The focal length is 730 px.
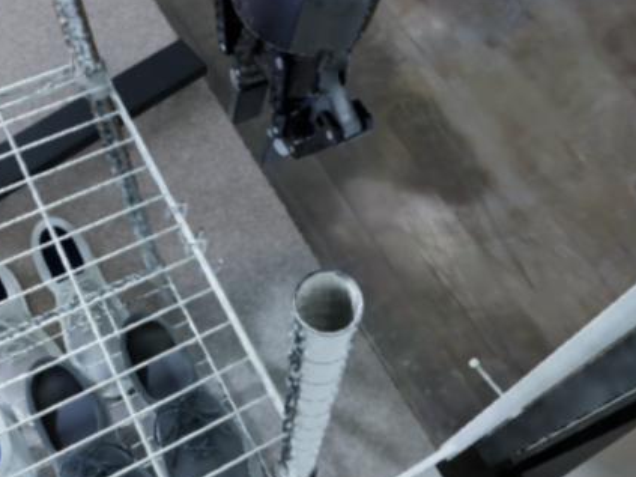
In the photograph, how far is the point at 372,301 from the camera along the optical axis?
46.66 inches

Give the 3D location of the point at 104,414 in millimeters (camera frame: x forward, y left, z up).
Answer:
(865, 251, -207)

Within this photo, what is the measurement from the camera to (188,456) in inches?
32.72

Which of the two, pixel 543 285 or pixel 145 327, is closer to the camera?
pixel 145 327

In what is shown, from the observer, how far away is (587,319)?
1196 millimetres

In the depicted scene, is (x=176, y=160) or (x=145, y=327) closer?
(x=145, y=327)

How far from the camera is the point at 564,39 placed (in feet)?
4.770

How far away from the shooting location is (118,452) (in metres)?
0.831

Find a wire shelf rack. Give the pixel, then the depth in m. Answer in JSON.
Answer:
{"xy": [321, 304], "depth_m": 0.250}

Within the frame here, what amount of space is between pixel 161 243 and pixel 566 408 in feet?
2.245

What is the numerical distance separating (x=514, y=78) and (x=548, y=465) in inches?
28.49

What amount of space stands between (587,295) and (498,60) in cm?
49.2

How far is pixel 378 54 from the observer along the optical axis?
140.7 centimetres

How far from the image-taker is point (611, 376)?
684mm

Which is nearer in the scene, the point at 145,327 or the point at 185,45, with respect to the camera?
the point at 145,327

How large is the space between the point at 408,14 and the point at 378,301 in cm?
61.6

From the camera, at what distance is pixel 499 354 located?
1.160m

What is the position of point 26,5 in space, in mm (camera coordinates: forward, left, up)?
(1395, 556, 445)
